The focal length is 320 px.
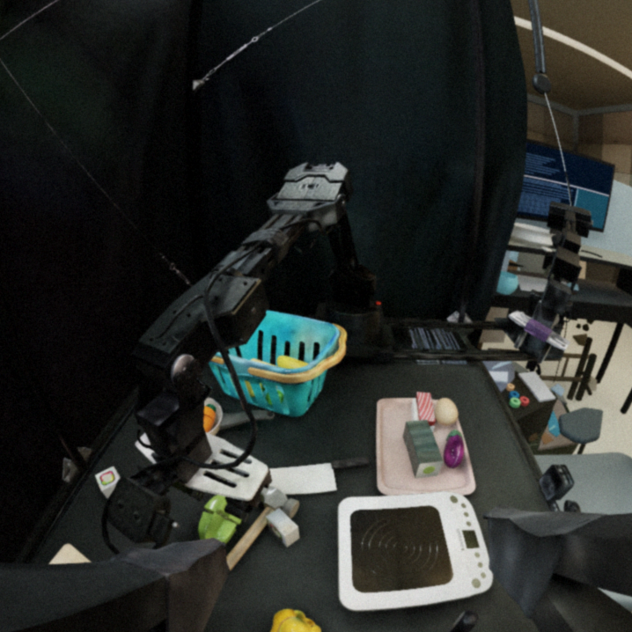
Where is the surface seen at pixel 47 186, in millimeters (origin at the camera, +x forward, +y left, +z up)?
(319, 389, 190)

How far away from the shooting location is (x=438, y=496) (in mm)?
349

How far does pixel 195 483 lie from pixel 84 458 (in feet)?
0.997

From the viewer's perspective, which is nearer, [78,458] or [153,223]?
[78,458]

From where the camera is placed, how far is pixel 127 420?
51.2 cm

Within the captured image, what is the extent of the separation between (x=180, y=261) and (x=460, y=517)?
0.807m

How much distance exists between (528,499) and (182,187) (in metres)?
0.988

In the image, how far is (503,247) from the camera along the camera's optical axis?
86.0 centimetres

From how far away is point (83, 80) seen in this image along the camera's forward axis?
12.58 inches

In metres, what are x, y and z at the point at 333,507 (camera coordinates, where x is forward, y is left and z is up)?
(0.380, -0.022, -0.261)

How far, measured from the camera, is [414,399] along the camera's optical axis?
21.65 inches

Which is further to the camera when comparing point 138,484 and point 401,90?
point 401,90

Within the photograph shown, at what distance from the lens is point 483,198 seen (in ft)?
2.412

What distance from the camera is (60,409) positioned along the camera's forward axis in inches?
14.39

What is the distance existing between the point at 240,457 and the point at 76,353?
0.393 m

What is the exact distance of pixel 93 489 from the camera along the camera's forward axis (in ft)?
1.190

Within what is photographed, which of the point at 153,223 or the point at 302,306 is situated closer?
the point at 153,223

